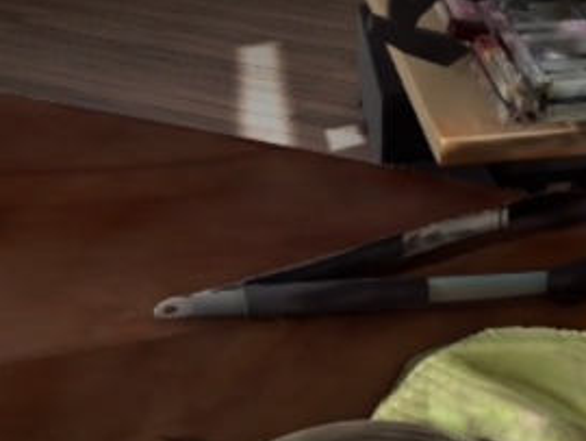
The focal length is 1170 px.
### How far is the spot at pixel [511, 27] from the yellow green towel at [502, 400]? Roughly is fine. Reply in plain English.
~44 cm

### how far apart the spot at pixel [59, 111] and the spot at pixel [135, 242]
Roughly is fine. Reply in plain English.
About 22 cm, straight-line.

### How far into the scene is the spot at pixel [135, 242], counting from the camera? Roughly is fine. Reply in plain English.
That's 81 cm.

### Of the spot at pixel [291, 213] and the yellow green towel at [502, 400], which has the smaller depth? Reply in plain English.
The yellow green towel at [502, 400], I think.

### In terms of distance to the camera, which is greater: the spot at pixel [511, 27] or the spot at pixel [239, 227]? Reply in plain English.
The farther one is the spot at pixel [511, 27].

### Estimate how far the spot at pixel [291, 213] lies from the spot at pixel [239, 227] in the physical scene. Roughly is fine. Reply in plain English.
It's about 4 cm.

